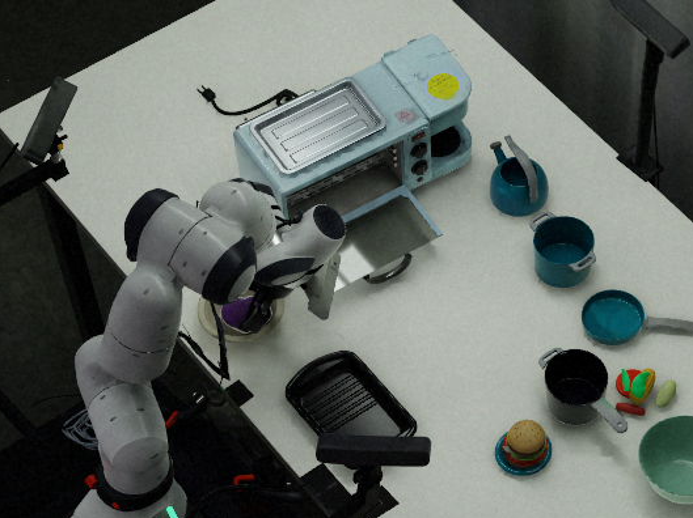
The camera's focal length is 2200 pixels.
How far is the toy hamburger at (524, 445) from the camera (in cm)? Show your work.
Real size ≈ 8.4 cm
Opposite edges: (524, 420), (524, 467)
Size in the image = 467 - 420 = 47 px
Depth = focal length · real size / size in the image = 2200 · 8.4 / 47 = 393.2 cm
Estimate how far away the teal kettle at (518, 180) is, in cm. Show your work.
Real size ≈ 13.9 cm
Opposite edges: (518, 146), (518, 216)
Size in the image = 216 - 146 = 70 px
Depth = focal length · real size / size in the image = 2200 · 13.9 / 70 = 436.9 cm
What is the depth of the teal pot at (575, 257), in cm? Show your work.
Real size ≈ 13.5 cm
Opposite edges: (560, 215), (567, 287)
Size in the image = √((567 - 560)² + (287 - 215)²) = 72 px
Depth = focal length · real size / size in the image = 2200 · 13.5 / 72 = 412.5 cm
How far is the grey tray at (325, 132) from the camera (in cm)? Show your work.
Real size ≈ 22.6 cm
Opposite edges: (264, 151), (370, 98)
Size in the image = √((370 - 264)² + (151 - 98)²) = 119 px
Depth = focal length · real size / size in the image = 2200 · 22.6 / 119 = 417.8 cm
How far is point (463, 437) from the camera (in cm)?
390.8
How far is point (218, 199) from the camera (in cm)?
341.1
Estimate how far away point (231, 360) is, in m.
4.02
